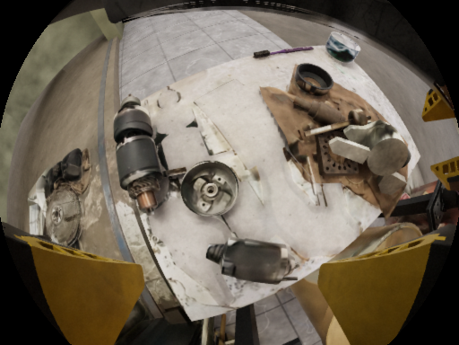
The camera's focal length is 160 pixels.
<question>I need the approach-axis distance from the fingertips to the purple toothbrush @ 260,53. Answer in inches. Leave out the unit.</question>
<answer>6.3</answer>
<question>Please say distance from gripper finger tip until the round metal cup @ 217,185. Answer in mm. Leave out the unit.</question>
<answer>154</answer>
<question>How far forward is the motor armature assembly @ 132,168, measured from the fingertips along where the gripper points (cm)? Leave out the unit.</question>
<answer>8.9</answer>
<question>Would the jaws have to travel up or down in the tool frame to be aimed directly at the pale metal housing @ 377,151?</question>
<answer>up</answer>
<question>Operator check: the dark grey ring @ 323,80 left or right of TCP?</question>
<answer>right</answer>
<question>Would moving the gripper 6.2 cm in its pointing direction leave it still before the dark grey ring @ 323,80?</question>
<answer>Yes.</answer>
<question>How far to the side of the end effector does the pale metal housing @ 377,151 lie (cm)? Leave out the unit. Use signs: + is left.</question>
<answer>-19.9</answer>
